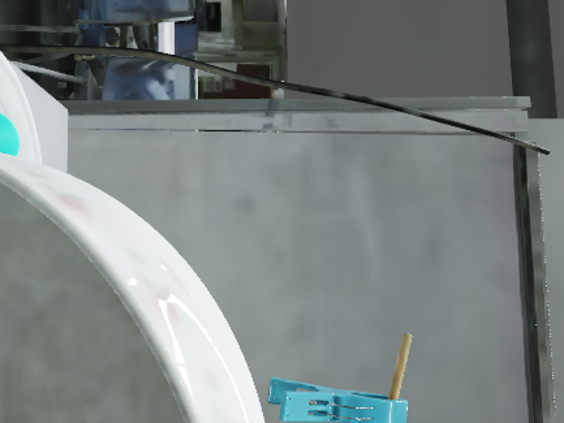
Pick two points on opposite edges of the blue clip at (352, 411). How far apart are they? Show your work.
Real span ≈ 12.5 cm
Endpoints: (267, 397), (406, 420)
Span in the image = √((406 − 267)² + (420 − 397)²) = 141 px
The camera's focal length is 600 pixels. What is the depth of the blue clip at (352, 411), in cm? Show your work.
Distance from the camera = focal length × real span / span in the image = 600 × 12.5 / 141 = 53.2 cm
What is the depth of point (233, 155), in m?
1.269
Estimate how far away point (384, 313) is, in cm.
126.1
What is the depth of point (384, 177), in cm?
129.6
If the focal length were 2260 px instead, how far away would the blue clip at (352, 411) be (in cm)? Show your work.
Distance from the camera = focal length × real span / span in the image = 2260 × 12.5 / 141 = 200.4 cm
